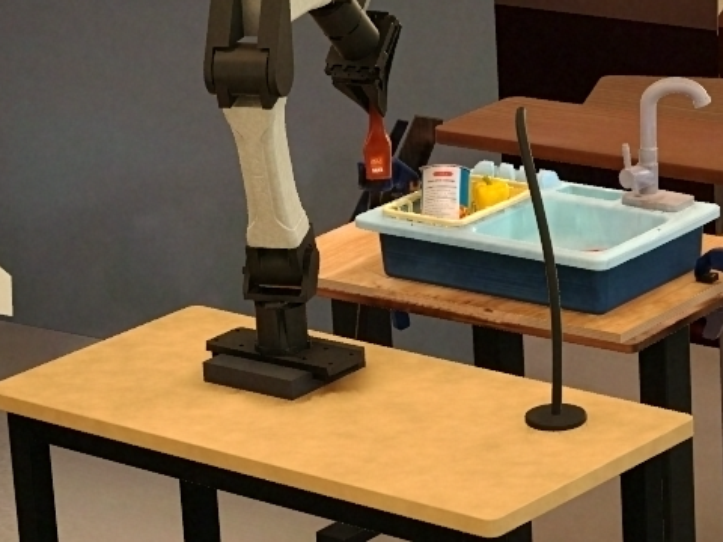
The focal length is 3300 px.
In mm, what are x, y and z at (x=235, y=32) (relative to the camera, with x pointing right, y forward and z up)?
(-147, 3854, 278)

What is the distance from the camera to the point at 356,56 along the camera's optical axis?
416.2 cm

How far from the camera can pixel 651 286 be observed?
4.136 meters

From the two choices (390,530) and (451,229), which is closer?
(390,530)

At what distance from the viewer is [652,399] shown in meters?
4.274

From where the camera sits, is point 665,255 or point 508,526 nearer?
point 508,526

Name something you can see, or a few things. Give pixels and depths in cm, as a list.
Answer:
- blue clamp [717,316]: 417.5 cm
- grey faucet spout [646,140]: 420.7 cm

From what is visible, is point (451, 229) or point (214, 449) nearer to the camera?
point (214, 449)

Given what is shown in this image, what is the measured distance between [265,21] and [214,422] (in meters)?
0.473

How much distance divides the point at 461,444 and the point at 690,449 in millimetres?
651

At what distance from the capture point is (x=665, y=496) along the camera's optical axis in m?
4.305

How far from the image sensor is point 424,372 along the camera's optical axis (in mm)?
3998

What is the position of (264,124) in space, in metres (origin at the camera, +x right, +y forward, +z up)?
(-0.113, 3.857, 0.171)

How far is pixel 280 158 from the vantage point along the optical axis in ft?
12.803

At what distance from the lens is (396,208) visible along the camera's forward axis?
4257 millimetres

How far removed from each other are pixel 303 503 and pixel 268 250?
363 mm

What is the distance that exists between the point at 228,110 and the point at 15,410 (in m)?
0.465

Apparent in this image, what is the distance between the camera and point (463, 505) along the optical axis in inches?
140.88
